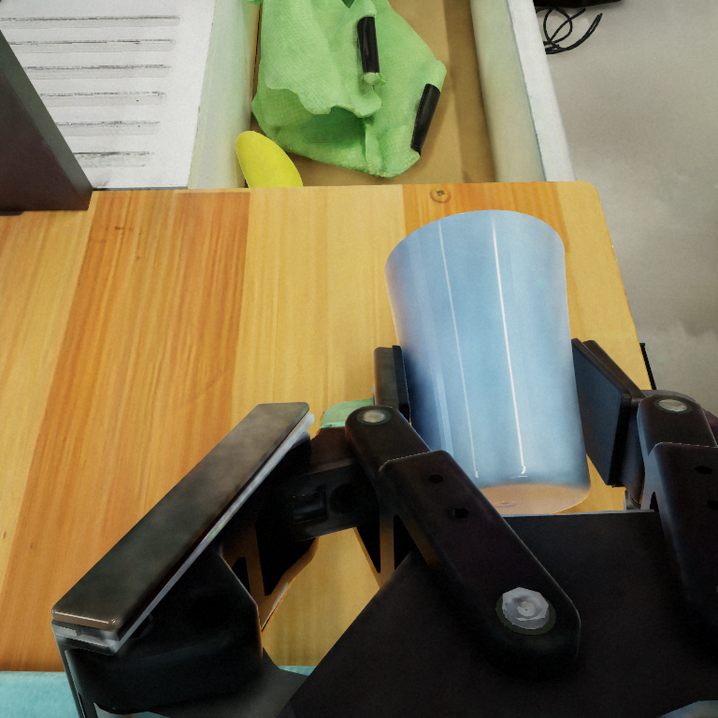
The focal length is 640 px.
| the surface at column 202, row 532 camera distance (centimetres) | 9.0 |
| closest to lens, the surface at column 104, row 27 or the surface at column 63, row 531 | surface at column 63, row 531 |
| closer: the surface at column 531, row 452 or the surface at column 664, row 141 | surface at column 531, row 452 |
| lens-to-surface at column 547, row 509 distance (centimetres) | 15.4 |
| the surface at column 177, row 117 distance from viewpoint (centimetres) | 27.4 |
